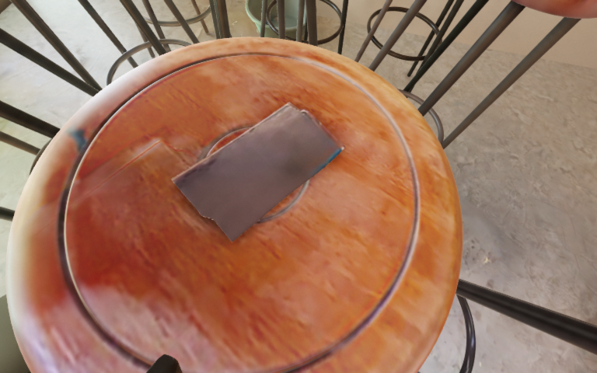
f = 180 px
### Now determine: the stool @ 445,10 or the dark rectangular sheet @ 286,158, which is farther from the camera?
the stool

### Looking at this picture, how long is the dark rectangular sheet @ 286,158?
11.6 centimetres

